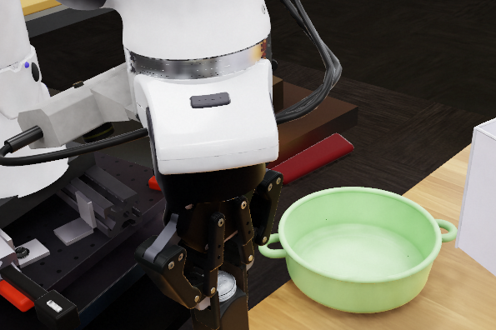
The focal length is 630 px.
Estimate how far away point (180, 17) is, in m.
0.331
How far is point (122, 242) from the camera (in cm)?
73.2
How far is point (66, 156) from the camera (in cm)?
35.5
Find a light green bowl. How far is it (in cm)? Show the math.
Pixel: (348, 246)
Opposite edges: (293, 203), (423, 288)
Apparent size = √((423 − 293)² + (288 − 203)²) = 155 px
Physical size ≈ 15.5 cm
Depth = focal length × physical size / apparent size = 630 × 15.5 / 155 = 63.0 cm
